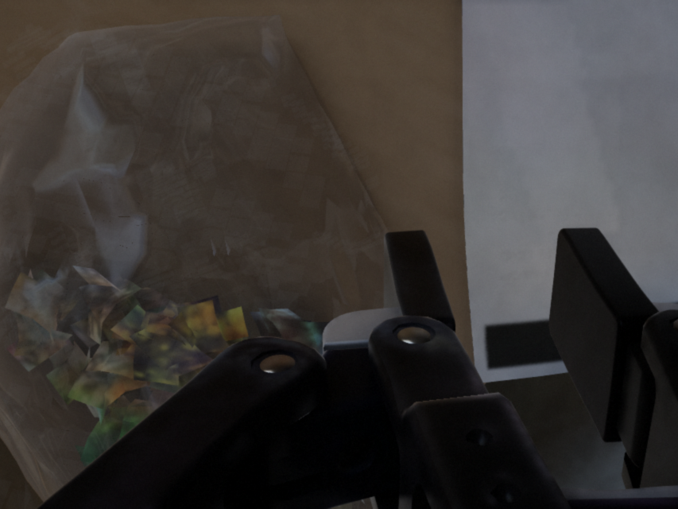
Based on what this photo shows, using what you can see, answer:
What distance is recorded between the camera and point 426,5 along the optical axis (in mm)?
271

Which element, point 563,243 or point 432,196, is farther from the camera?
point 432,196

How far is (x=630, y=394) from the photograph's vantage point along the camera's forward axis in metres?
0.135

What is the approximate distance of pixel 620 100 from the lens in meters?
0.284

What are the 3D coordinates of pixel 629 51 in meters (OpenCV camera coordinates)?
(0.086, -0.060, 0.278)

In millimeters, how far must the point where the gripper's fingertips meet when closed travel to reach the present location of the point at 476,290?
136

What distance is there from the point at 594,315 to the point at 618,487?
0.269 metres

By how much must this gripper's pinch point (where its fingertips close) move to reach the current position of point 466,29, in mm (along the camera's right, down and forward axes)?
(10, -70, 100)

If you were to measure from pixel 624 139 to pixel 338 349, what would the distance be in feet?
0.606

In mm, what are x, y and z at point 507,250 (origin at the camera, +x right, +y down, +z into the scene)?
(54, -1, 302)

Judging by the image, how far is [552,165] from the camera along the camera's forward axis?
0.291 meters

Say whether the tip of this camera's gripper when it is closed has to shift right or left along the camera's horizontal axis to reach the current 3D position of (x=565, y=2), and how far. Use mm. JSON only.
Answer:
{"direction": "right", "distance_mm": 38}

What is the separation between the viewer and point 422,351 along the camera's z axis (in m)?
0.122

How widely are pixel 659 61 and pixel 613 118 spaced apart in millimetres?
21

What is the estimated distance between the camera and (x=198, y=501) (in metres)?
0.099

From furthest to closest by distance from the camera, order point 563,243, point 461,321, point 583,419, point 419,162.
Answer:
point 583,419 → point 461,321 → point 419,162 → point 563,243

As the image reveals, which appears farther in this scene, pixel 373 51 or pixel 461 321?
pixel 461 321

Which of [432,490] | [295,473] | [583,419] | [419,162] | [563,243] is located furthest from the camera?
[583,419]

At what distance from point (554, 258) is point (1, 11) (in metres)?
0.185

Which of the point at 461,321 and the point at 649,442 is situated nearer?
the point at 649,442

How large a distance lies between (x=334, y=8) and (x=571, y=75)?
73 millimetres

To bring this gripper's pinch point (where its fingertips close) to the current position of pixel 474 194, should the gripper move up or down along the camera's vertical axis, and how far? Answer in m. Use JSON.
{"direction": "up", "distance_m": 0.023}

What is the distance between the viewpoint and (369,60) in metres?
0.277

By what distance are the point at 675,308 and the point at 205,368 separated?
73 millimetres

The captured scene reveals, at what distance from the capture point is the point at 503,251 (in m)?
0.302

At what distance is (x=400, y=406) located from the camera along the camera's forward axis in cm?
11.1

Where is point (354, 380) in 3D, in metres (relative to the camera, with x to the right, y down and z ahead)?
(0.002, 0.017, 0.126)
